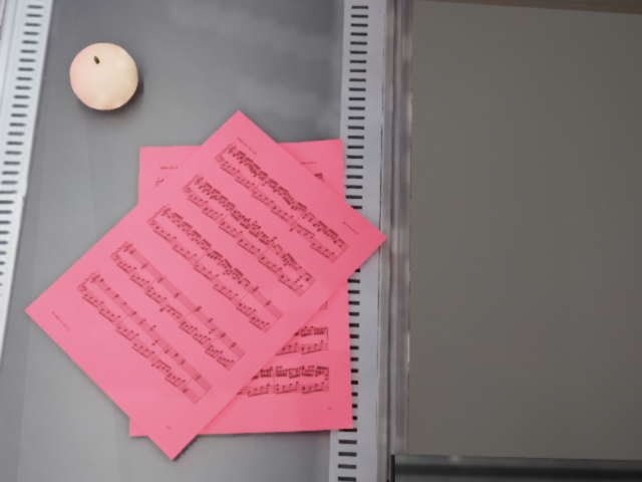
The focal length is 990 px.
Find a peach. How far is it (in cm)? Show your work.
Location: (103, 64)
Endpoints: (70, 76), (137, 76)
Size in the image = 137 - 70 = 67 px
True size ≈ 6.7 cm
Depth = focal length · true size / size in the image = 990 · 6.7 / 67 = 99.0 cm
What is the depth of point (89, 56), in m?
1.000
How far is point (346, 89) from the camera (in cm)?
104.4
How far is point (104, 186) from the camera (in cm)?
101.8
